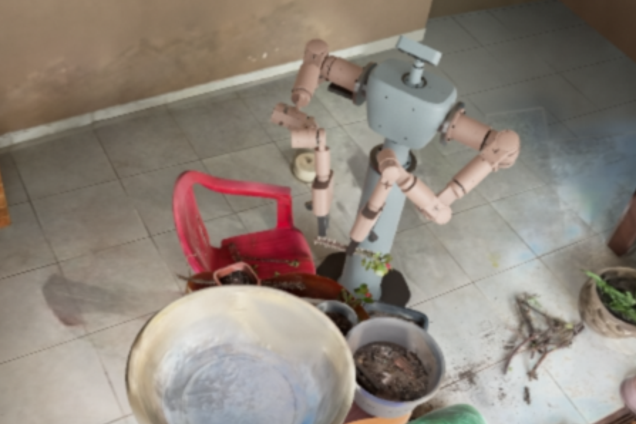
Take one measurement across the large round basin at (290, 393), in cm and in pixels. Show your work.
Physical span ≈ 60.6 cm
Edge pixels: (125, 380), (355, 380)
Span in pixels = 355 − 125 = 230 px
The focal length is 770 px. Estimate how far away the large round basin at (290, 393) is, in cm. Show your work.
Distance = focal length × physical span / span in pixels = 770 × 60.6 / 230 = 202.9 cm
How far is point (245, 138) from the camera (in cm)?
421.1
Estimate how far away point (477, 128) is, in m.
2.672
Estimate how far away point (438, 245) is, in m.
3.891
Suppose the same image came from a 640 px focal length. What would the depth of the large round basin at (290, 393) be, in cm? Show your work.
Distance = focal length × physical span / span in pixels = 640 × 60.6 / 230 = 168.6 cm
